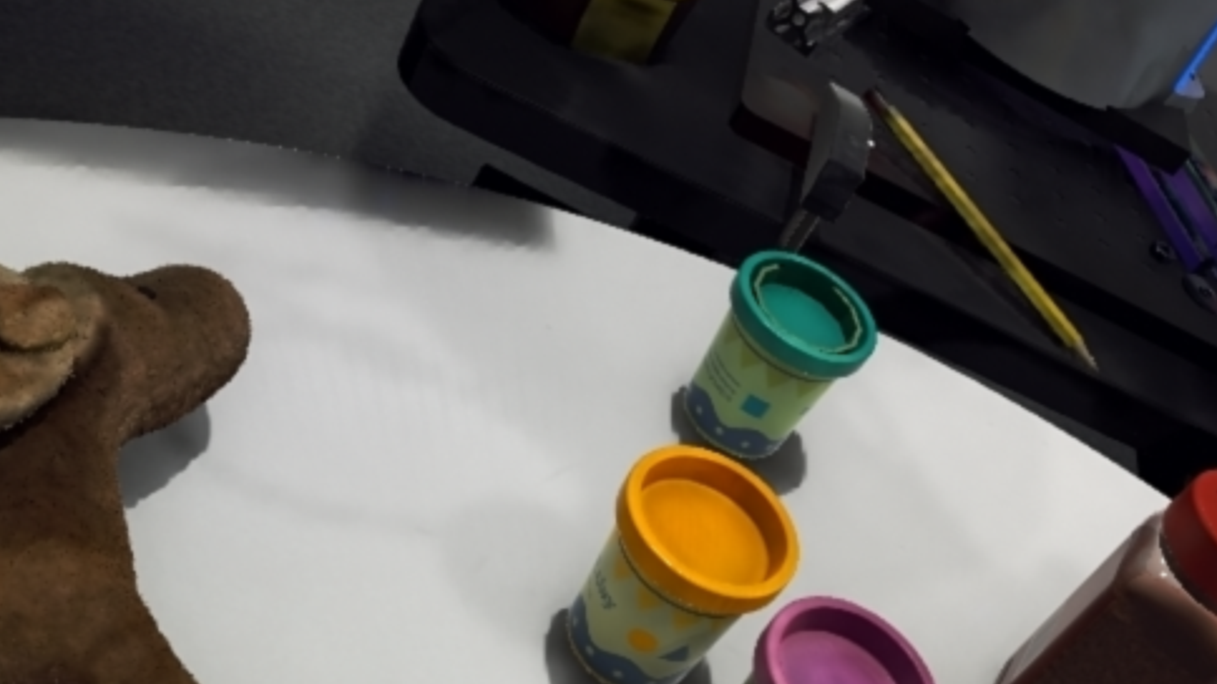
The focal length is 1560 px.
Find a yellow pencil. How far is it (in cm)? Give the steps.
Position in the image: (886, 114)
Edges: (867, 89), (1097, 371)
Apparent span = sqrt((1097 - 867)^2 + (371 - 89)^2) = 364 px
Real span ≈ 15.2 cm
Depth = focal length * real span / apparent span = 1560 * 15.2 / 364 = 65.1 cm
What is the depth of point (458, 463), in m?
0.46
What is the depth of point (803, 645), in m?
0.40
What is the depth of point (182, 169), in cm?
49.3
